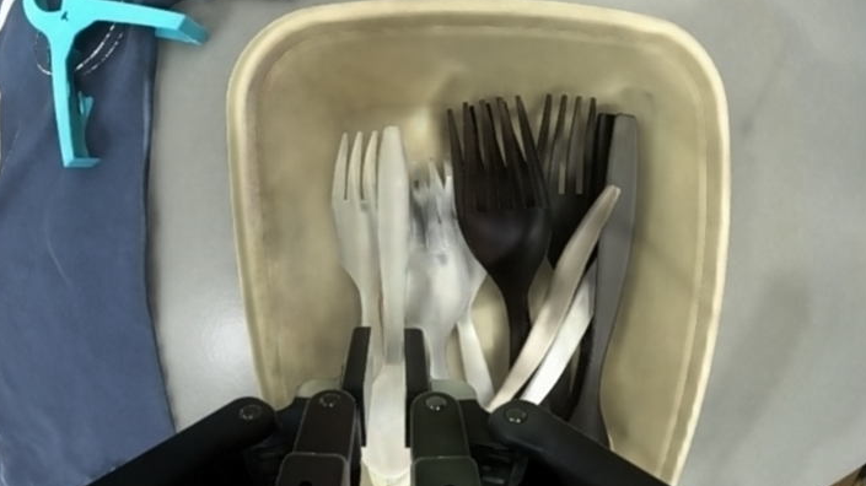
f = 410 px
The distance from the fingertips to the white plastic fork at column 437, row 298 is 2.6 cm.
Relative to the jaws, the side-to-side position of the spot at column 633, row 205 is 8.6 cm to the right.
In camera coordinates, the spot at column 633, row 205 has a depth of 12.9 cm.
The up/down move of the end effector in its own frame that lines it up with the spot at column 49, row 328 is 1.1 cm down.
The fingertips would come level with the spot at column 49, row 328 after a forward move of 2.1 cm.
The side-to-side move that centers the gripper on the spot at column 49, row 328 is 18.4 cm to the left.
